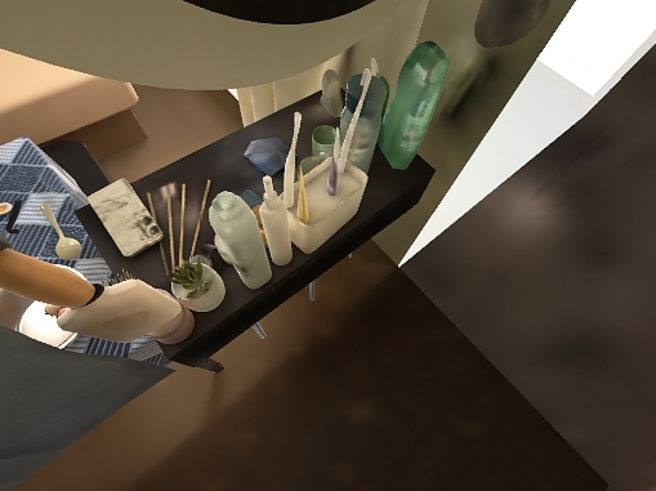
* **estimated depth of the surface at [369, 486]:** 107.9 cm.
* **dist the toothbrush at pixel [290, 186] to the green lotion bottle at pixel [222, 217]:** 16.3 cm.
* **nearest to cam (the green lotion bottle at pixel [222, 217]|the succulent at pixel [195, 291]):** The green lotion bottle.
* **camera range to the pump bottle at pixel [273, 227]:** 45.5 cm.
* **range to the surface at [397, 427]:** 117.3 cm.
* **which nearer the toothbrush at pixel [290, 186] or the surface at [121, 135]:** The toothbrush at pixel [290, 186].
